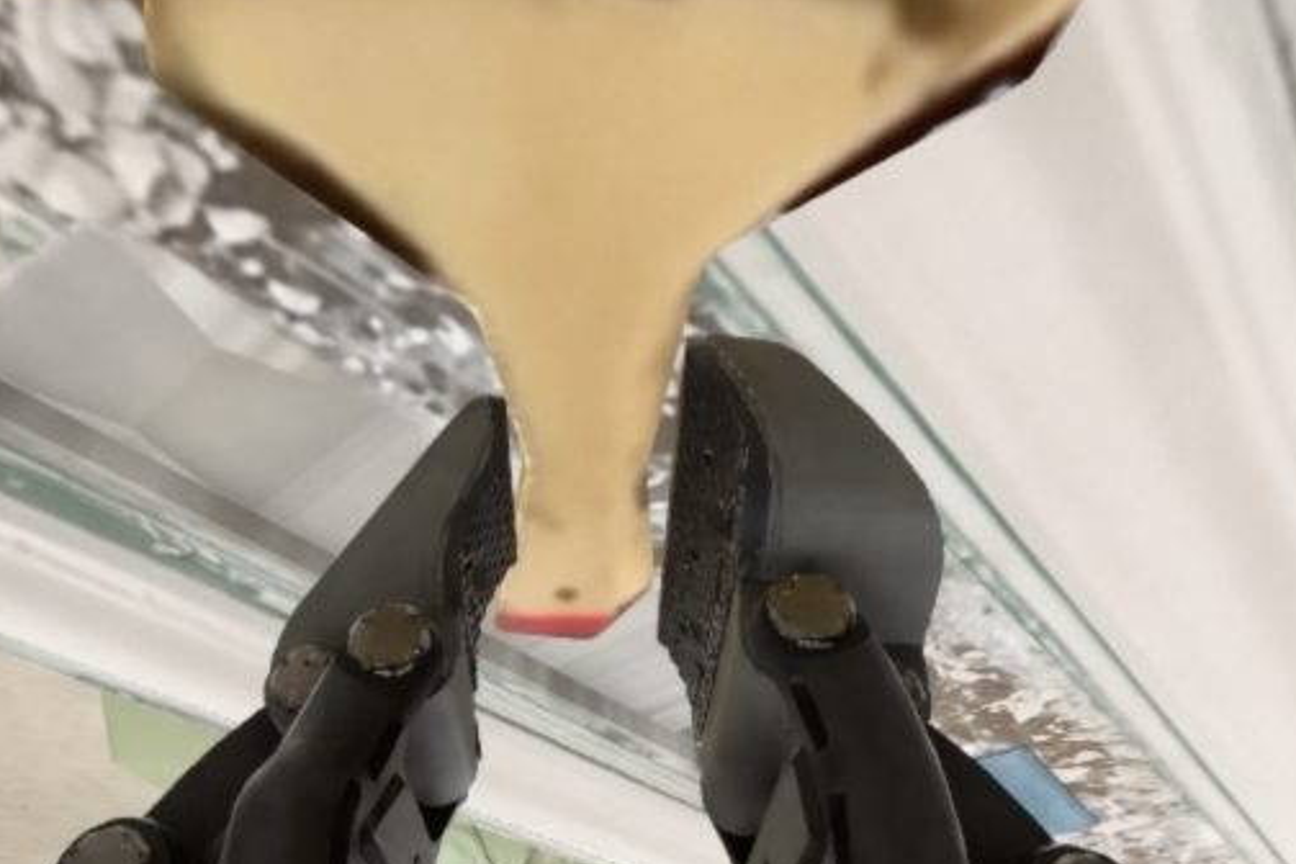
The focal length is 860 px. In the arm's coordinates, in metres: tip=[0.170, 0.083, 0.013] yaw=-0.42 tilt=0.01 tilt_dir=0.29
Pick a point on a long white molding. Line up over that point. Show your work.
Long white molding: at (75, 520)
Spot straight below the gripper: (588, 157)
Offset right in the picture ≈ -0.149 m
Offset up in the picture ≈ -0.098 m
Picture right, in the arm's axes = (cos(yaw), sin(yaw)) = (cos(-0.42), sin(-0.42)) = (0.913, -0.408)
Picture up, in the arm's axes = (-sin(yaw), cos(yaw)) = (0.408, 0.913)
Move = offset right × picture right + offset up × picture up = -0.149 × (0.913, -0.408) + (-0.098) × (0.408, 0.913) = (-0.176, -0.029) m
Goal = tip + move = (0.170, 0.083) + (-0.176, -0.029) = (-0.006, 0.054) m
Length of the move = √((-0.176)² + (-0.029)²) = 0.178 m
Lined up before moving (within 0.02 m)? 0.178 ≥ 0.02, so no
